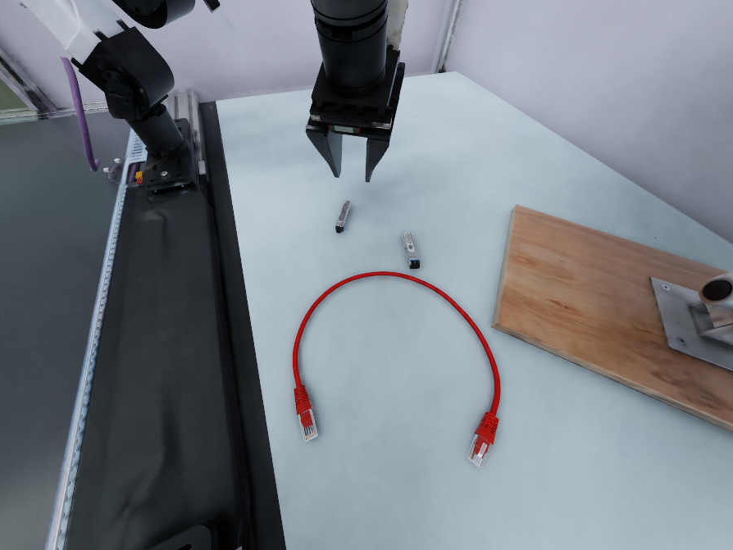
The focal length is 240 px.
The range from the camera to the red ethernet cable at pixel (296, 344) is 10.3 in.
From the viewpoint of this photo, the spot at pixel (61, 330) is 9.9 in away.
The estimated depth of the spot at pixel (409, 261) from the camera is 13.0 in.
Looking at the spot at pixel (161, 116) and the red lead plug at pixel (484, 433), the camera sits closer to the red lead plug at pixel (484, 433).
In this photo, of the spot at pixel (61, 356) and the spot at pixel (673, 305), the more distant one is the spot at pixel (673, 305).
The distance from the camera to the spot at pixel (255, 484) comes out to 8.7 in.
From the lens, the spot at pixel (187, 224) is about 13.3 in away.
